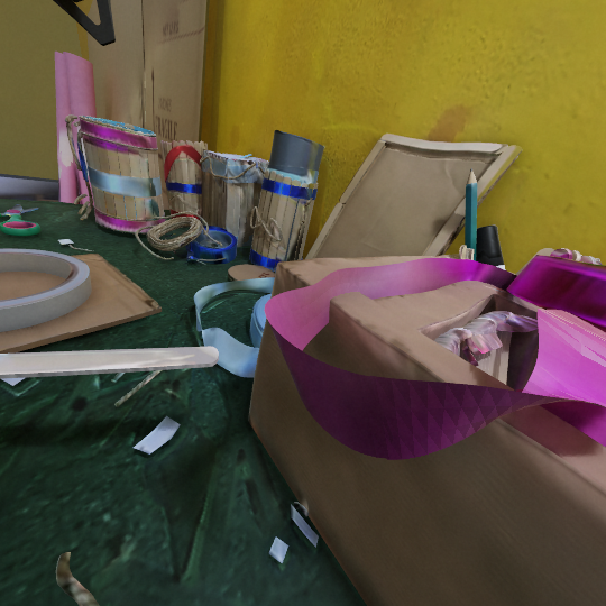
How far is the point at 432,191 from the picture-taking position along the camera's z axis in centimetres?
22.4

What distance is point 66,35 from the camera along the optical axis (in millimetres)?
1449

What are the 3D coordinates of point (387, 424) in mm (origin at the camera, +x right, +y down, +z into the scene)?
(15, 22, 44)

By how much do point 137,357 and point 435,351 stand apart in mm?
101

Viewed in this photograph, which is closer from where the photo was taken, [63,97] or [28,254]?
[28,254]

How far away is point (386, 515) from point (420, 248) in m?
0.195

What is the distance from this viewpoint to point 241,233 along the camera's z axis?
0.397m

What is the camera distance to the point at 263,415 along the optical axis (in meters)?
0.131

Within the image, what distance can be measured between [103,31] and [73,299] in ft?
0.911

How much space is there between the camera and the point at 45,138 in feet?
5.109

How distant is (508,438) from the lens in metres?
0.051

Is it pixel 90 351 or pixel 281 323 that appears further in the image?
pixel 90 351

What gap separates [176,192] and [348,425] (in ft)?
1.506

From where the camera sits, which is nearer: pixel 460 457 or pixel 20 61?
pixel 460 457

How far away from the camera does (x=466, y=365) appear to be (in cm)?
6.8

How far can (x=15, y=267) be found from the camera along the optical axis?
21.1 centimetres

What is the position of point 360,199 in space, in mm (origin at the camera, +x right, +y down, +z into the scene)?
(61, -105, 274)
